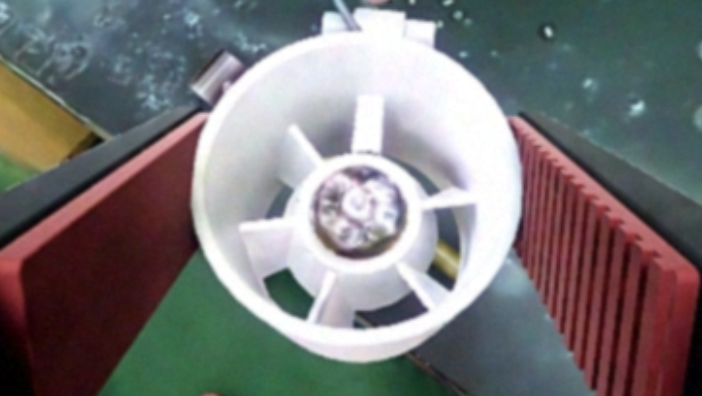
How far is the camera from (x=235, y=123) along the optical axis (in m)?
0.115

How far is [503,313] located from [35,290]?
0.271 m

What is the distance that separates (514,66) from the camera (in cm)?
33.5

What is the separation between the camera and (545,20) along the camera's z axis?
0.337 metres

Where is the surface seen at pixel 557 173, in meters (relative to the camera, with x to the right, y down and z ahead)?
(0.029, -0.004, 0.085)

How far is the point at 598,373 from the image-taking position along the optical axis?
72 mm

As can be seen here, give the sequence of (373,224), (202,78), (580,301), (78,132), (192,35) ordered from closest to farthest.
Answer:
(580,301)
(373,224)
(202,78)
(192,35)
(78,132)

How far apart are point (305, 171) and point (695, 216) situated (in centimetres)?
8.9

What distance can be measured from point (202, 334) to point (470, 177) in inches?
41.42

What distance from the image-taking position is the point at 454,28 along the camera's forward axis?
350 millimetres

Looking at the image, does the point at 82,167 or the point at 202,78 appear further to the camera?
the point at 202,78

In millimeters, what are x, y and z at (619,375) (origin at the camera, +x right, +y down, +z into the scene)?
(28, 18, 64)

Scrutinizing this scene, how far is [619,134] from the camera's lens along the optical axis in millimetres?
311

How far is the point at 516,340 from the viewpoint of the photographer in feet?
0.981

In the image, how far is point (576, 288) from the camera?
3.04 inches

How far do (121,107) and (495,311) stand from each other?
25.9cm

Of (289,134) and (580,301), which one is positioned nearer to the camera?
(580,301)
